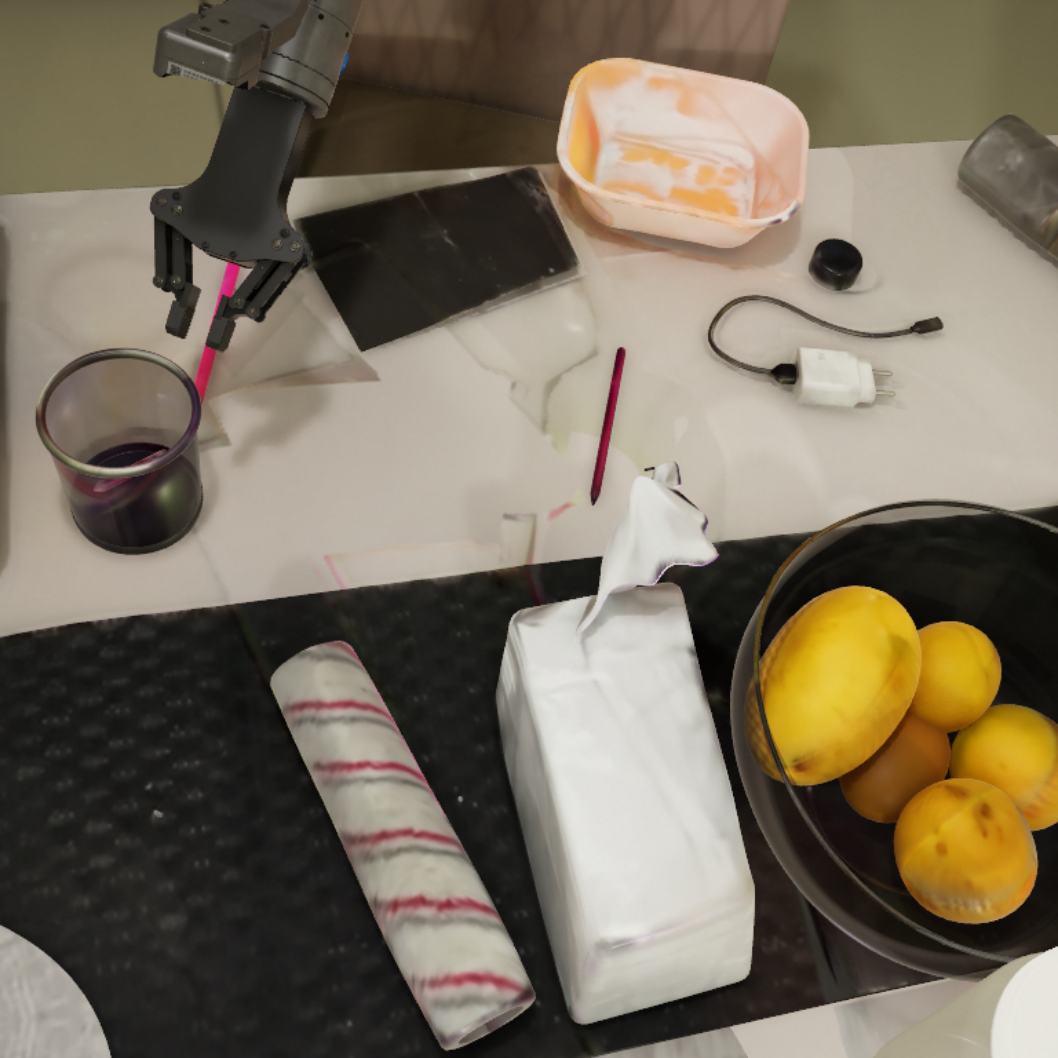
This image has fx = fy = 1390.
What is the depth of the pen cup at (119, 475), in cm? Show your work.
Physical size ~ 12.8 cm
Edges: (116, 348), (122, 553)
Size in the image = sqrt((122 - 116)**2 + (553 - 348)**2) = 205 px
Distance from the camera = focal length * physical size / size in the image = 1390 * 12.8 / 205 = 86.8 cm
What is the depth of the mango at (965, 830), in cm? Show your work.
Physical size ~ 8.0 cm
Edges: (965, 778), (965, 922)
Size in the image = 922 - 778 = 144 px
Distance from the camera = focal length * physical size / size in the image = 1390 * 8.0 / 144 = 77.2 cm
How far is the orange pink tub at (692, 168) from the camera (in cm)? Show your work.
Physical size ~ 19.2 cm
Edges: (559, 130), (806, 178)
Size in the image = sqrt((806 - 559)**2 + (178 - 130)**2) = 252 px
Distance from the camera = focal length * physical size / size in the image = 1390 * 19.2 / 252 = 105.9 cm
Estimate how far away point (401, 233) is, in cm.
104.1
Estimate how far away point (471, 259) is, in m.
1.03
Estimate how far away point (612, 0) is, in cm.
148.9
